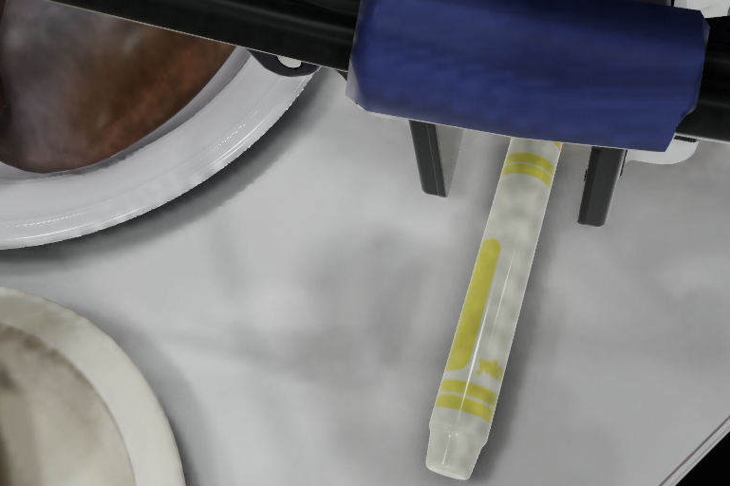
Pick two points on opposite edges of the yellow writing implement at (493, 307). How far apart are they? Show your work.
Actual size: about 1.4 cm
Edge pixels: (464, 299), (519, 314)
Size in pixels = sqrt((519 - 464)^2 + (314 - 299)^2) = 57 px
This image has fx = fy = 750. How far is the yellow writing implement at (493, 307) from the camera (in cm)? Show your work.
Depth = focal length * actual size / size in pixels = 750 * 1.4 / 57 = 18.4 cm
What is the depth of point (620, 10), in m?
0.060
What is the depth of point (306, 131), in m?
0.231
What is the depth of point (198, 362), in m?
0.200
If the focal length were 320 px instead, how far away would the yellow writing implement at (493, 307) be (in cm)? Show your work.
Depth = focal length * actual size / size in pixels = 320 * 1.4 / 57 = 7.9 cm
